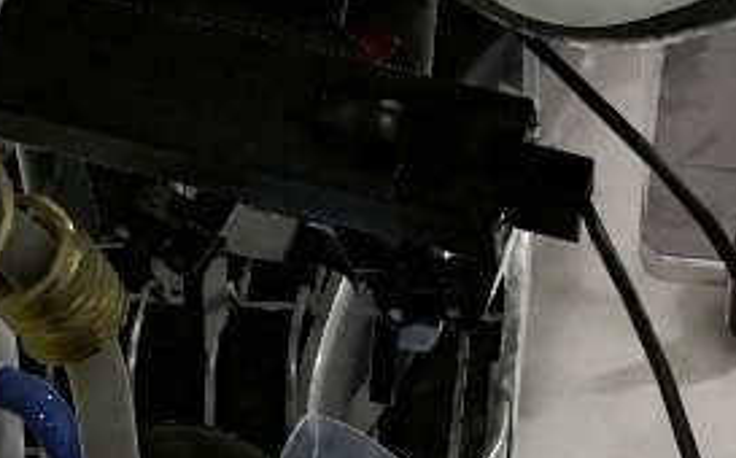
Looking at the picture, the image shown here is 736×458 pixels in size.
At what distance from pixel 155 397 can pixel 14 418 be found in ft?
0.520

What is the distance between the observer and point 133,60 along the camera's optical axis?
612 mm

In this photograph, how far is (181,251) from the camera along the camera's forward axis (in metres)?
0.751

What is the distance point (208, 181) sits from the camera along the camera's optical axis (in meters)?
0.610

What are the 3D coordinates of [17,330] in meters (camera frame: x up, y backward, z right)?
(-0.023, -0.548, -0.079)

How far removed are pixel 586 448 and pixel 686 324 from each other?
3.66 inches

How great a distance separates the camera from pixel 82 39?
61.6 centimetres

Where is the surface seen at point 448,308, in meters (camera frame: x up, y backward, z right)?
(-0.024, -0.731, 0.024)

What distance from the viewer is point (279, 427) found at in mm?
996

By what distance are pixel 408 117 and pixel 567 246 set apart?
20.28 inches

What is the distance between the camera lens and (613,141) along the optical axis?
3.827 feet

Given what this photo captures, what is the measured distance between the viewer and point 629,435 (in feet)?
3.283

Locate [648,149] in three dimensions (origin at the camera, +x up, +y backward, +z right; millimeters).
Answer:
(21, -643, 74)

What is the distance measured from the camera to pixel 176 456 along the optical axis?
862mm

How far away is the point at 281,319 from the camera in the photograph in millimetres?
1051
